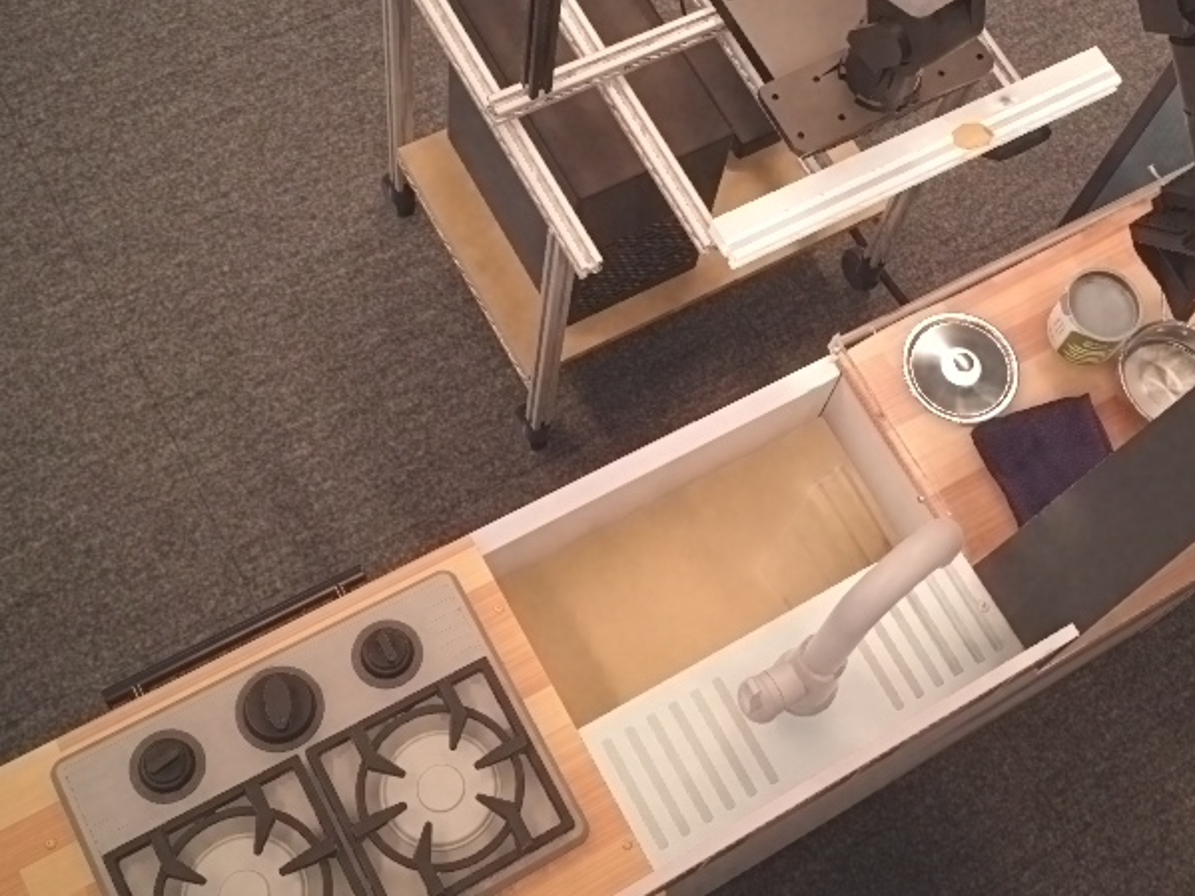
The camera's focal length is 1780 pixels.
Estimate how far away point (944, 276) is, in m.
2.05
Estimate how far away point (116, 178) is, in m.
1.93
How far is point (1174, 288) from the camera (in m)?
1.21
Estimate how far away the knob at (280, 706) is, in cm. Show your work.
Physical span ≈ 4.6 cm
Endpoints: (253, 734), (305, 682)
Apparent span = √((305 - 253)² + (734 - 682)²) = 74 px
Distance = focal length · physical span / apparent span = 1780 · 4.6 / 74 = 110.6 cm
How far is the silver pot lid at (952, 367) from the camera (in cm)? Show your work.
Physical span ≈ 9.6 cm
Endpoints: (901, 367), (1019, 367)
Apparent span = 1019 - 901 = 118 px
Distance = focal length · physical span / apparent span = 1780 · 9.6 / 118 = 144.8 cm
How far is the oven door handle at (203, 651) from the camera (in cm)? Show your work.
Physical span ≈ 19.7 cm
Endpoints: (106, 700), (364, 572)
Apparent span = √((364 - 106)² + (700 - 572)²) = 288 px
Distance = focal length · physical span / apparent span = 1780 · 19.7 / 288 = 121.8 cm
